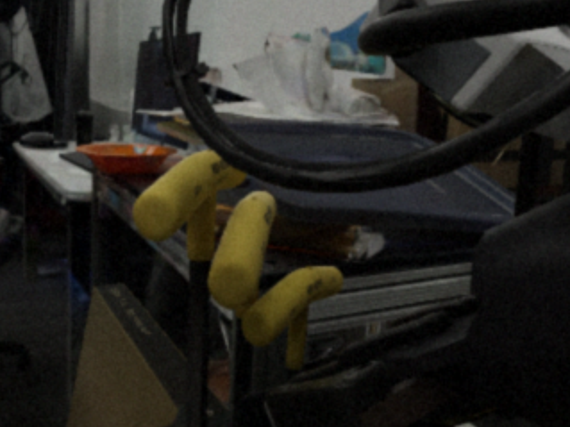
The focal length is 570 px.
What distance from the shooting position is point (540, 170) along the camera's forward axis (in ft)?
3.31

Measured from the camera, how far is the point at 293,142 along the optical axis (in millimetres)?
729

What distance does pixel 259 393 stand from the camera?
0.846 ft

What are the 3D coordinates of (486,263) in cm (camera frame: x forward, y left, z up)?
(18.8, -6.1, -1.4)

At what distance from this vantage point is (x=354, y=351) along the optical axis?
0.22 metres

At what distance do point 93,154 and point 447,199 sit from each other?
52.5 cm

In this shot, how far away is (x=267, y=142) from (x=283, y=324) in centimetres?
47.8

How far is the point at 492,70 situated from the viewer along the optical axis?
12.7 centimetres

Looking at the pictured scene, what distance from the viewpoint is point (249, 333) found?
24.3cm

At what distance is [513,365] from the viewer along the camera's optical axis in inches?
6.87

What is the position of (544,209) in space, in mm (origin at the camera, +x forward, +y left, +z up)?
(189, -79, 2)

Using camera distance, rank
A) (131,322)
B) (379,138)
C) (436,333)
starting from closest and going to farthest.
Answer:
(436,333) < (131,322) < (379,138)

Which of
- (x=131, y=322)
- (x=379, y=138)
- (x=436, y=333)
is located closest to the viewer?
(x=436, y=333)

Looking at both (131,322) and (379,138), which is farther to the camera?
(379,138)

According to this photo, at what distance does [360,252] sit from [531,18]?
48.0cm

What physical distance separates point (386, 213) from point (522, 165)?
0.21 meters

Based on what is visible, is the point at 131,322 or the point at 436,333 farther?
the point at 131,322

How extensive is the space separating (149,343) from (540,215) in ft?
1.95

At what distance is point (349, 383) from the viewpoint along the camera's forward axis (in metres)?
0.18

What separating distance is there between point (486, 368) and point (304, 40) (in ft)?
2.79

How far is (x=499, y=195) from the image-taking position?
730mm

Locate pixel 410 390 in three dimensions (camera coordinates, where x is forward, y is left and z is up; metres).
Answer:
(0.184, -0.036, -0.052)

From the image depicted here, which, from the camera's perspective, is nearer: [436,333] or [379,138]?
[436,333]
